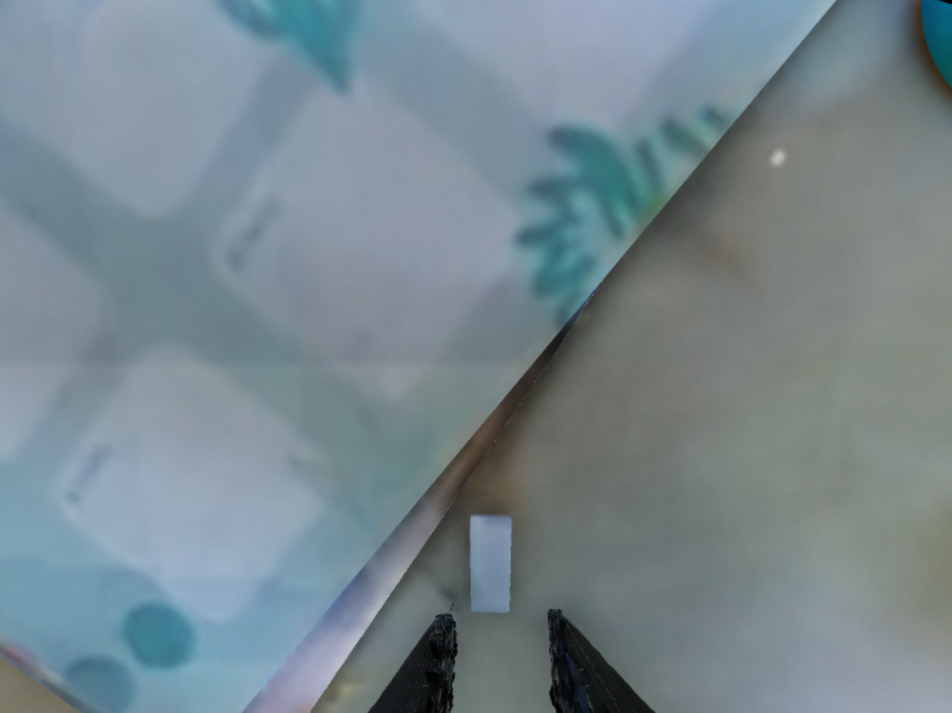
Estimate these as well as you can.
[request] For the fingers to point straight at the spot at (290, 688), how much horizontal and vertical travel is needed in centimetres? Roughly is fine.
[reply] 6 cm left and 3 cm down.
[request] To center the spot at (16, 601) on the gripper's axis, what sideways and vertical motion is required in centimetres? Roughly is fine.
[reply] 14 cm left and 1 cm up.
[request] Quick check: fingertips to the spot at (290, 688), along the approach axis, how far in centimetres? Roughly is fine.
[reply] About 1 cm.
